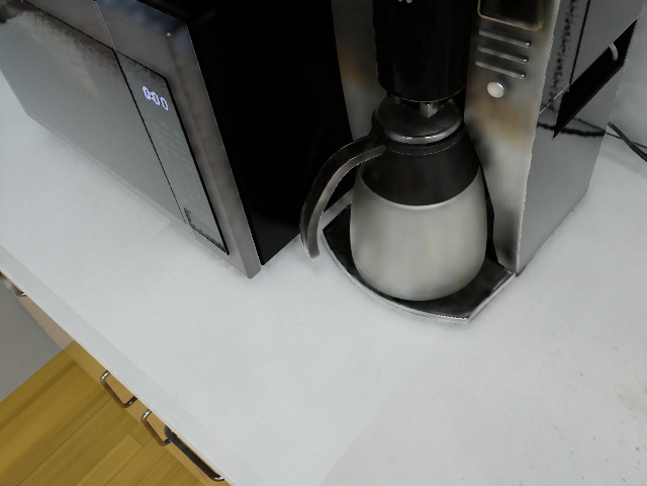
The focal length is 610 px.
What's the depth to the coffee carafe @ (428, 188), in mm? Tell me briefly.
I'd estimate 554 millimetres.
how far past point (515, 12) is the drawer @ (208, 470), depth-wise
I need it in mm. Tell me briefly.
That's about 267 millimetres.
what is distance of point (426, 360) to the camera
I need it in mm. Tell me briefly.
Around 621 millimetres.
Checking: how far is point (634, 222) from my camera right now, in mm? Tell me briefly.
705 millimetres from the camera.
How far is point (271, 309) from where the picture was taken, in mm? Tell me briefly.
Roughly 684 millimetres from the viewpoint.
